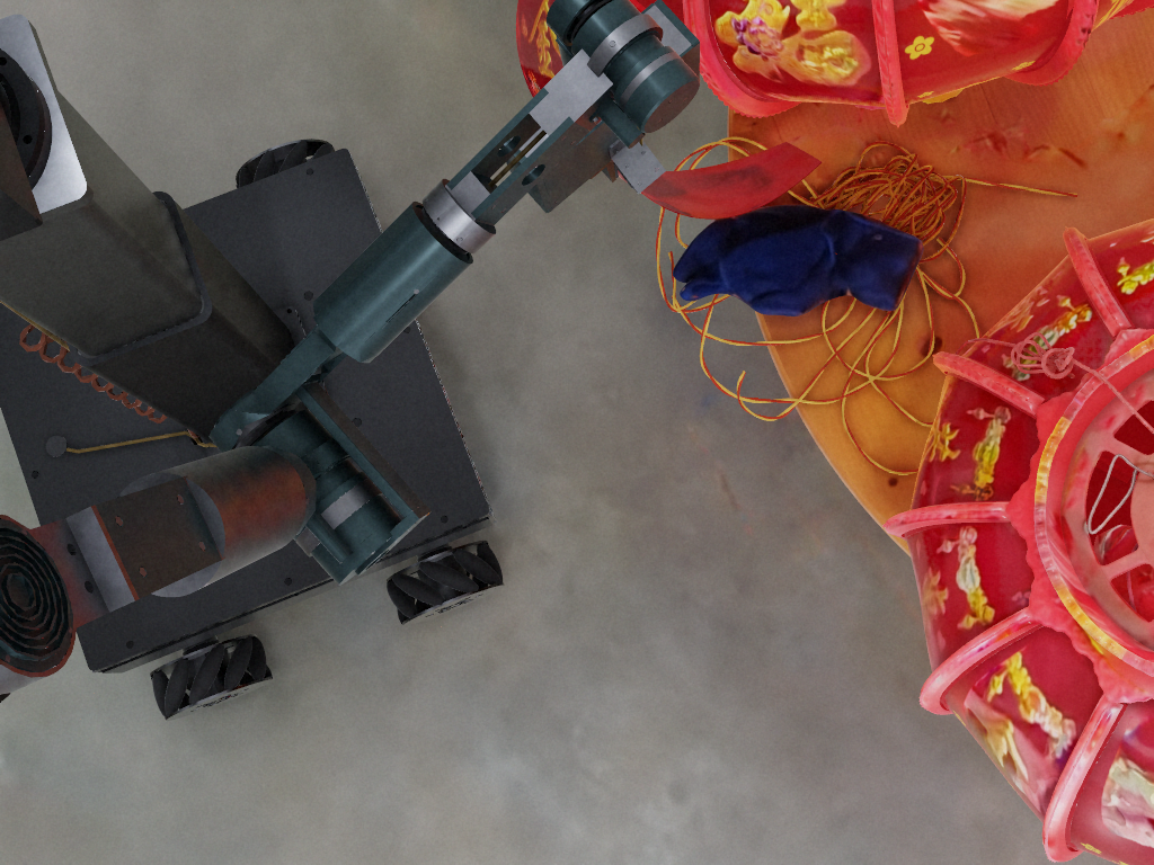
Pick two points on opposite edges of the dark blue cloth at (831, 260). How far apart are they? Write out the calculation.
Actual span ≈ 23.8 cm
Endpoints: (678, 260), (919, 260)
Span in the image = 919 − 678 = 241 px
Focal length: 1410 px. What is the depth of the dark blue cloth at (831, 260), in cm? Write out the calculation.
Depth = focal length × actual span ÷ span in the image = 1410 × 23.8 ÷ 241 = 139.2 cm
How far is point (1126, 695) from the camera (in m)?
1.018
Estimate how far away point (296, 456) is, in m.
0.865
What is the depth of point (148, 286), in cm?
122.3
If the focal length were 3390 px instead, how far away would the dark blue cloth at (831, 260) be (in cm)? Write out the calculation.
Depth = focal length × actual span ÷ span in the image = 3390 × 23.8 ÷ 241 = 334.8 cm
